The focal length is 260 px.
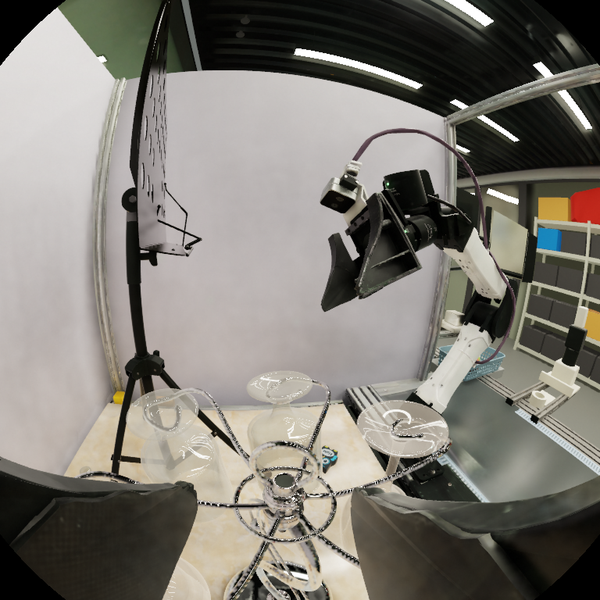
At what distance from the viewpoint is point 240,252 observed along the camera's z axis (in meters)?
0.643

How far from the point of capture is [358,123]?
2.008 ft

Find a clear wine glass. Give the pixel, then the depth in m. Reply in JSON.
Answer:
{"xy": [381, 415], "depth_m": 0.183}

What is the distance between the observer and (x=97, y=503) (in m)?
0.027

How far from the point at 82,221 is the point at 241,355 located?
567mm

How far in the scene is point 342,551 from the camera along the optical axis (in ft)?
0.270

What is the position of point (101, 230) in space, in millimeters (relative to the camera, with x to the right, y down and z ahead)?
(-512, -180, 524)

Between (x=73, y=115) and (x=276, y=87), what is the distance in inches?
20.47

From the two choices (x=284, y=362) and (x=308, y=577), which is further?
(x=284, y=362)

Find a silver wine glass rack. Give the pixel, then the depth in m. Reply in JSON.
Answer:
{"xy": [278, 583], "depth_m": 0.209}

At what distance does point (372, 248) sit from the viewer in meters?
0.267

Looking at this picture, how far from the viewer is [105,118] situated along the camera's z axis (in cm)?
44.8

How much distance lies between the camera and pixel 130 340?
0.634 metres

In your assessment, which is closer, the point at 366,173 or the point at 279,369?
the point at 366,173

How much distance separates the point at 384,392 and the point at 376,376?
67 mm

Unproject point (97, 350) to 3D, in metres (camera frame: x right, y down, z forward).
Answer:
(-0.566, 0.141, 0.571)

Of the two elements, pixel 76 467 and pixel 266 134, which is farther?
pixel 266 134

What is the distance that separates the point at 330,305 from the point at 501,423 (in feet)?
2.283

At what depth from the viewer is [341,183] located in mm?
323

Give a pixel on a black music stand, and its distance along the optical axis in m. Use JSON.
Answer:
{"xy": [142, 214], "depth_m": 0.175}
